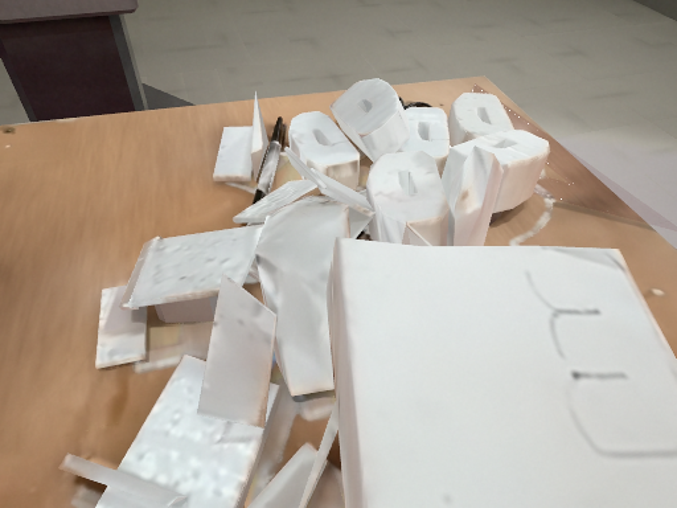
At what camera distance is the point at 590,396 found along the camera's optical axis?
0.140 m

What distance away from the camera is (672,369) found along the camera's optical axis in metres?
0.147

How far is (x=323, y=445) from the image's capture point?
6.37 inches

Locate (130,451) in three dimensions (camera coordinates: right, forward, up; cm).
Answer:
(-8.1, 18.8, -7.7)

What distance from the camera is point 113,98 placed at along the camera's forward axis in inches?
21.57

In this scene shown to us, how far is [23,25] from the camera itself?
473 mm

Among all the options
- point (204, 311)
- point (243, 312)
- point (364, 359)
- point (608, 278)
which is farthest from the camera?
point (204, 311)

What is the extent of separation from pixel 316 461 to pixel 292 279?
7.9 centimetres

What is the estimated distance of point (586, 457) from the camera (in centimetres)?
13.0

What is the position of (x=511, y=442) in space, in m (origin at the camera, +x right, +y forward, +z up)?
(0.047, 0.131, -0.051)

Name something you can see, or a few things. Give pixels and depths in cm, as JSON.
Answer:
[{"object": "styrofoam offcut", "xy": [247, 382], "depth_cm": 20.0}]

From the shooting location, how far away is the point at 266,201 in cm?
28.6

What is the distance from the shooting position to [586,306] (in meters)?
0.159

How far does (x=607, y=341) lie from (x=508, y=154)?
0.153 m

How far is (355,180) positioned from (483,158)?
4.62 inches

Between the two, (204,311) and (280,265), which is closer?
(280,265)

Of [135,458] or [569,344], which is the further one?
[135,458]

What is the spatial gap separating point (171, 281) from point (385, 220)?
0.348 feet
